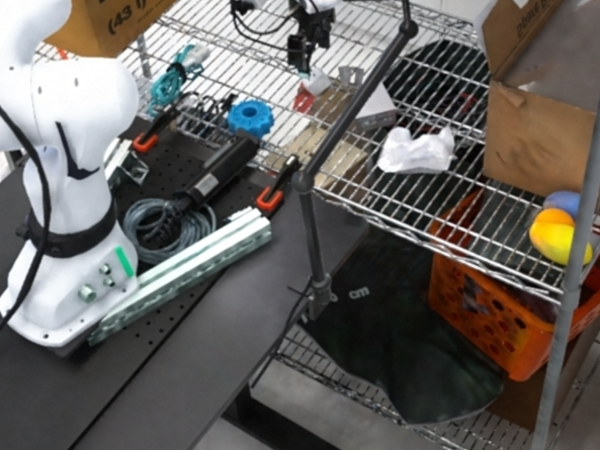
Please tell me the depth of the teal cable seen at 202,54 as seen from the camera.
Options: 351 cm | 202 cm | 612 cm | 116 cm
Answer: 202 cm
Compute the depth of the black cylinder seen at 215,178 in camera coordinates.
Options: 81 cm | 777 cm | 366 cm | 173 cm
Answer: 173 cm
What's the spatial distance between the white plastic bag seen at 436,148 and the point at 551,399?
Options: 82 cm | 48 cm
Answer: 48 cm
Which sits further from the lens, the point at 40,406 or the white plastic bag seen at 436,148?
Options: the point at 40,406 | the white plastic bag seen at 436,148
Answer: the white plastic bag seen at 436,148
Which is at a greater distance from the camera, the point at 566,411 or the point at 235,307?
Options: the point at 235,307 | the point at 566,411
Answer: the point at 566,411
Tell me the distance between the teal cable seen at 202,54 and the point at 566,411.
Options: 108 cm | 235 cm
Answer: 108 cm
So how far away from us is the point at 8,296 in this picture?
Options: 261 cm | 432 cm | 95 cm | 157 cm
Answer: 157 cm
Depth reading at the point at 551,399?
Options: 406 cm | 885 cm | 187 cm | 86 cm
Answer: 187 cm
